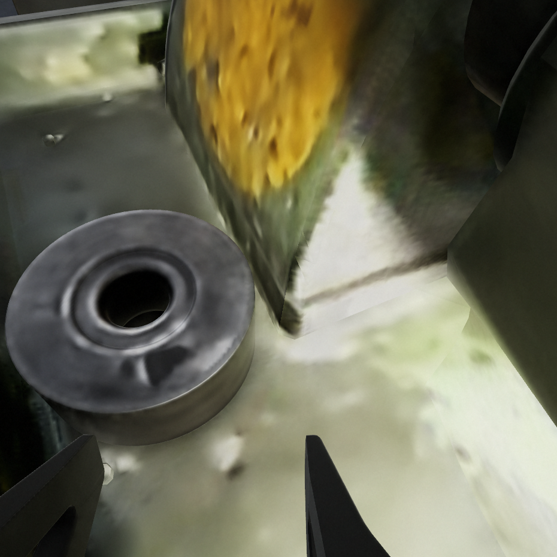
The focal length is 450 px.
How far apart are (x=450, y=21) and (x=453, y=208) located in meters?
0.080

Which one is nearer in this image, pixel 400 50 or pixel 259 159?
pixel 400 50

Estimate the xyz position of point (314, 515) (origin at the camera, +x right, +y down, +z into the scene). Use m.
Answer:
(0.007, 0.043, 0.082)

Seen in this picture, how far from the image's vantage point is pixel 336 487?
0.085m

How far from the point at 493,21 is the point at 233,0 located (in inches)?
4.82

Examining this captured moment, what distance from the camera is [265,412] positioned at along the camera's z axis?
199mm

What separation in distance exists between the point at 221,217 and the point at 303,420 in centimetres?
12.3

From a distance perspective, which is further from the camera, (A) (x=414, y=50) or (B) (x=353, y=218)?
(B) (x=353, y=218)

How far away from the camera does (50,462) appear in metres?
0.095

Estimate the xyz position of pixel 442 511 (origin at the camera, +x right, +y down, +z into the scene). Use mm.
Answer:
(64, 91, 179)

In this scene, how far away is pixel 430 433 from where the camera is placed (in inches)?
7.65

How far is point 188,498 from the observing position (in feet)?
0.593

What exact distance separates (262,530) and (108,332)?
95 millimetres

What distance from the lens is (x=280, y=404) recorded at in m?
0.200

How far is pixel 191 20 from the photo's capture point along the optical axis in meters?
0.248

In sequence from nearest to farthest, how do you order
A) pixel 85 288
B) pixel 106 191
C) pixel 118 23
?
1. pixel 85 288
2. pixel 106 191
3. pixel 118 23

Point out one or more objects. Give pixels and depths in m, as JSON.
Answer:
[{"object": "dark grey wheel", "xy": [97, 363], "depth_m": 0.167}]

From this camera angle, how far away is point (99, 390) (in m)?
0.161
